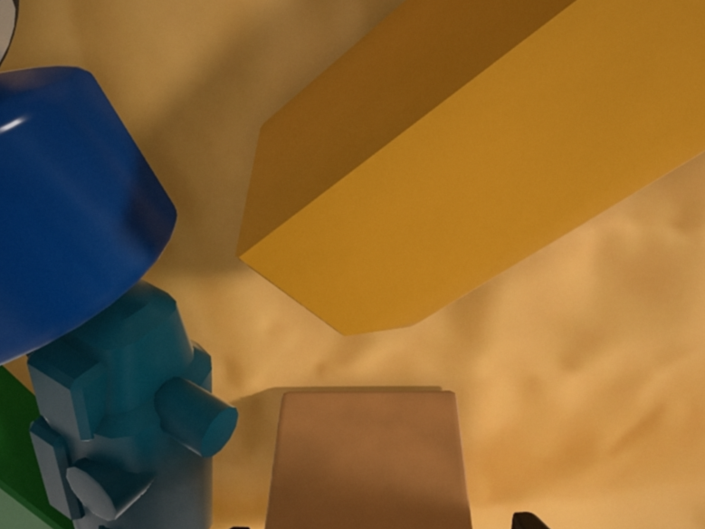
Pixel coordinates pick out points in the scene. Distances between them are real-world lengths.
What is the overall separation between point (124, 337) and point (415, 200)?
4.8 cm

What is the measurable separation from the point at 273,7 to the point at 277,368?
6.0 cm

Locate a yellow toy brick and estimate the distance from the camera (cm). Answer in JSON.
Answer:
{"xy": [486, 113], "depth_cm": 5.6}

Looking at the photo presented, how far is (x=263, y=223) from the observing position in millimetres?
67

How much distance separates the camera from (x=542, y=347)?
112 millimetres

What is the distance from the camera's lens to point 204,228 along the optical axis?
99mm

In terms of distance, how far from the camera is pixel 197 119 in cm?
8.9

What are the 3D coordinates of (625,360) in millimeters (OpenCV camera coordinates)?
(46, 16, 113)

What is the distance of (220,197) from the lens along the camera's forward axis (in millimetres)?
96

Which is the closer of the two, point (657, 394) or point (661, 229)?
point (661, 229)

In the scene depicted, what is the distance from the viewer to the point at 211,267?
0.104 metres

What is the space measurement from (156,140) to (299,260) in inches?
1.39

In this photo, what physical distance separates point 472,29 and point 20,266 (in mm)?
57

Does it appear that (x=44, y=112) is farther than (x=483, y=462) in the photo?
No

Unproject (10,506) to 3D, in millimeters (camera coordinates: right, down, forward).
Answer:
(-57, 40, 116)

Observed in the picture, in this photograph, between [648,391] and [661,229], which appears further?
[648,391]

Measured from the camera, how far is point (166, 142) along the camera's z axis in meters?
0.091

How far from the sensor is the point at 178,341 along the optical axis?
3.92 inches
